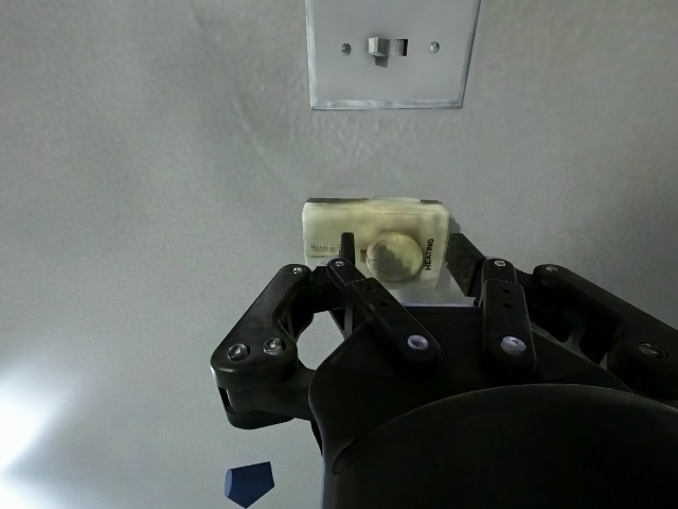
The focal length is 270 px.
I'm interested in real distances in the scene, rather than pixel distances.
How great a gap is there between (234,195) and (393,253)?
0.147 m

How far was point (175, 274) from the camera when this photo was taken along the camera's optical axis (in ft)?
0.922

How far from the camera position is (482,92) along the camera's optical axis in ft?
0.660

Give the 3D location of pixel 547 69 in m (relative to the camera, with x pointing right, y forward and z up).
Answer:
(0.148, 0.194, 0.131)

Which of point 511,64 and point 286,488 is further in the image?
point 286,488

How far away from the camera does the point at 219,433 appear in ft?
1.339

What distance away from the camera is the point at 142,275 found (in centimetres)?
28.3

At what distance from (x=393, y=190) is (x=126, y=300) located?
30.4 centimetres

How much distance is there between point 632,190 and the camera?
23.2 cm

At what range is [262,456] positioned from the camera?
43.4 centimetres

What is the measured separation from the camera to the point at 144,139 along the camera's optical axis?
0.729ft

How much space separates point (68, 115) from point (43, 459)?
58.3cm

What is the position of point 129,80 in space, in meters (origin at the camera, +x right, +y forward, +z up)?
(-0.156, 0.203, 0.130)

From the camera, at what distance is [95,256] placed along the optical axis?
0.898 ft

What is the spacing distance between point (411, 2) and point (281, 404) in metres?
0.235

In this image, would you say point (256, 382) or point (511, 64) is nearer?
point (256, 382)

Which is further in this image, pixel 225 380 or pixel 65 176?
pixel 65 176
